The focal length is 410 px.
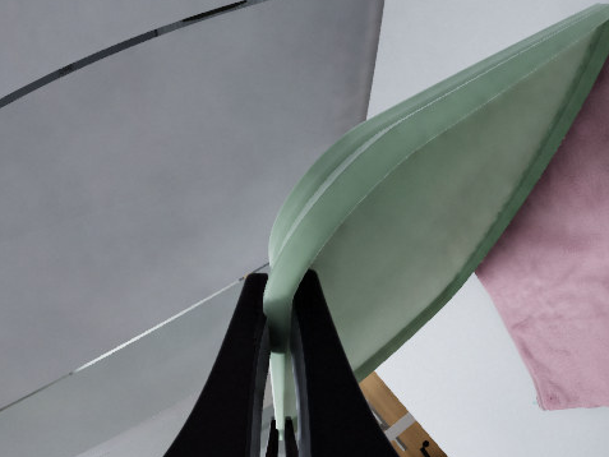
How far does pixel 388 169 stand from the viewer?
0.067 m

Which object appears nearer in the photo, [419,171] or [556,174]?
[419,171]

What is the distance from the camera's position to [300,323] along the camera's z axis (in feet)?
0.272

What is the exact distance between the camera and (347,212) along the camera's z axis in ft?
0.220

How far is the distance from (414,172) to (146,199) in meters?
0.308

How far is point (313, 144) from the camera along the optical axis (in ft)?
1.543

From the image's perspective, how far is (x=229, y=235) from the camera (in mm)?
494

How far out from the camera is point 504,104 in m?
0.136

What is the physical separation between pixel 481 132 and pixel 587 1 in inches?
7.31

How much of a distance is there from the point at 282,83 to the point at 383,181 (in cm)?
29.9

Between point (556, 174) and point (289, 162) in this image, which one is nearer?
point (556, 174)

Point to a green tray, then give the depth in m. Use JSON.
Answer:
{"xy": [475, 167], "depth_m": 0.165}

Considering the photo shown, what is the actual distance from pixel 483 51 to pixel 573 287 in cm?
22.6

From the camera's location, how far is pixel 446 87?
8.7cm

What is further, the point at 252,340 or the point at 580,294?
the point at 580,294

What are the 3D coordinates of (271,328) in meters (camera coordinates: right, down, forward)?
(-0.007, 0.023, 0.091)

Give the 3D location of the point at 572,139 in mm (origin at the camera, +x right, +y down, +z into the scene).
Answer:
(206, -64, 258)

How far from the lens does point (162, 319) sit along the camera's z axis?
0.538 metres
